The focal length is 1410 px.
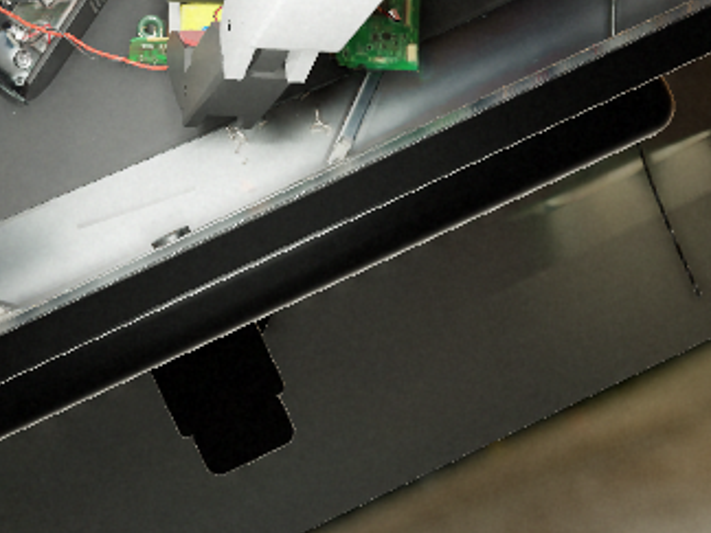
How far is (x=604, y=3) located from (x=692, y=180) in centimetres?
13.8

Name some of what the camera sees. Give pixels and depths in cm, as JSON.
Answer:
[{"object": "black monitor", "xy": [301, 229], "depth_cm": 46.0}]

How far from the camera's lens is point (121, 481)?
0.967 m

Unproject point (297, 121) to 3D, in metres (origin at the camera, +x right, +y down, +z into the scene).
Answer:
(-0.040, -0.100, 0.971)

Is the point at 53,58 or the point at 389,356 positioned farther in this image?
the point at 389,356

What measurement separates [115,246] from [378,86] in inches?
8.36

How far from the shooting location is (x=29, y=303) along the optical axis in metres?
0.954

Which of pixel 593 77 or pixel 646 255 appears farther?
pixel 646 255

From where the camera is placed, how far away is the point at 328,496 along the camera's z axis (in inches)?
38.76

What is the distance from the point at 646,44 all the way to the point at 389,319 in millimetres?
530

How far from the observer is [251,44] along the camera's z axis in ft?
2.124

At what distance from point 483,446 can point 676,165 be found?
237 millimetres

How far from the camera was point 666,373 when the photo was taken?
101.5 centimetres

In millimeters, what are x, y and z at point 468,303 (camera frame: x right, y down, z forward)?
(78, 26, 991)

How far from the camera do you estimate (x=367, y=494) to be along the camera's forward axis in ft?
3.240

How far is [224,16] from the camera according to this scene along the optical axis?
2.289 ft

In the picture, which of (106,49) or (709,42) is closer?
(709,42)

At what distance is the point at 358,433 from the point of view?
0.985 metres
